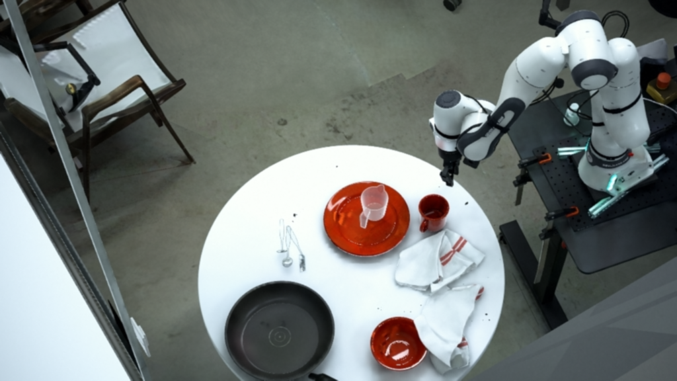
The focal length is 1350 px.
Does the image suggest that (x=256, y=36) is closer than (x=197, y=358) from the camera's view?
No

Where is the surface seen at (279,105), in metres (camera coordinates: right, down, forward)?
(-0.226, -0.328, 5.231)

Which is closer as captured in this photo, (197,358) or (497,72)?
(197,358)

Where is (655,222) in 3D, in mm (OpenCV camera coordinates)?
(941, 95, 4021)

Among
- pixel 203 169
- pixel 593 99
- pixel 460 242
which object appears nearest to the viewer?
pixel 593 99

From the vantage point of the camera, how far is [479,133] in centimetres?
364.4

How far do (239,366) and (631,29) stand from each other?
2409 mm

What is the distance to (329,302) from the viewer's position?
3980mm

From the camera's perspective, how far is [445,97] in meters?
3.727

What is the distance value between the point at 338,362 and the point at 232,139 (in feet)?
4.932

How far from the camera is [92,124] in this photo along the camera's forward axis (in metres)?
4.678

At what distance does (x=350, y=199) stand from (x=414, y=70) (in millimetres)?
1292

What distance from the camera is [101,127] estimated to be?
468.8 cm

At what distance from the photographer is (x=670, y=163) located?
411.7 centimetres

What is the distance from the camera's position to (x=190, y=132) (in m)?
5.176

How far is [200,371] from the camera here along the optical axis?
467.1 centimetres

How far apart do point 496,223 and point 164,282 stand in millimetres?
1220
